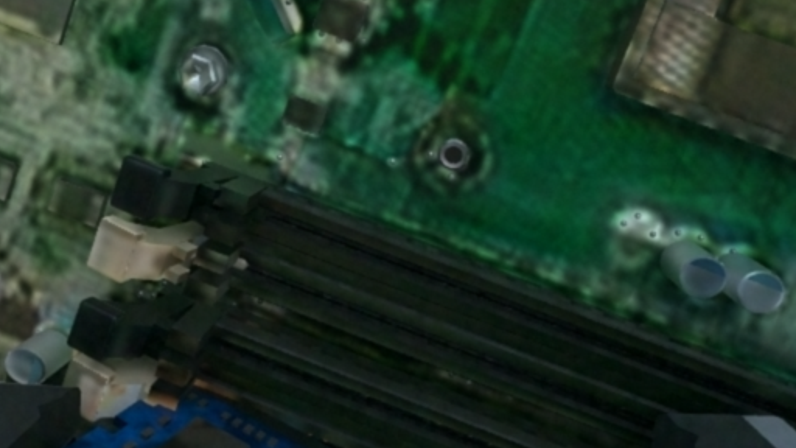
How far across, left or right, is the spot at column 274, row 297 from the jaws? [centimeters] 1.4 centimeters left
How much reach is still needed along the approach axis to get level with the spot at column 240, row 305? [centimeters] roughly 1.4 centimeters
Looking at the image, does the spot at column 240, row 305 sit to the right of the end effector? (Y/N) N
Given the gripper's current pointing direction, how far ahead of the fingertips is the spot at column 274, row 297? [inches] roughly 0.3 inches
